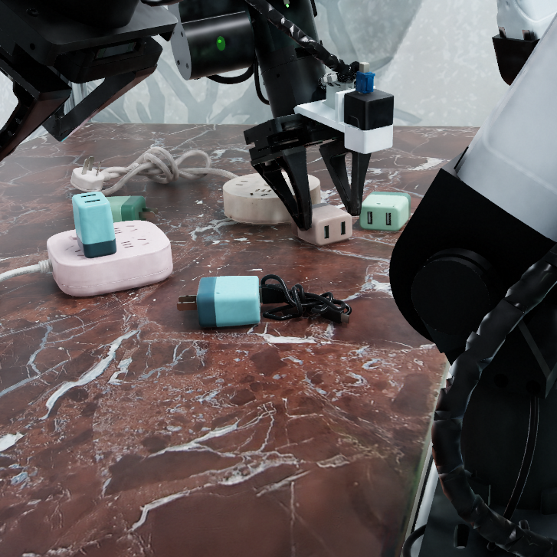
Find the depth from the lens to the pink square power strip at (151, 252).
0.694m
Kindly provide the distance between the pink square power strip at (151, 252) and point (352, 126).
0.194m
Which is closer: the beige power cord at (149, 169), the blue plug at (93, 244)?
the blue plug
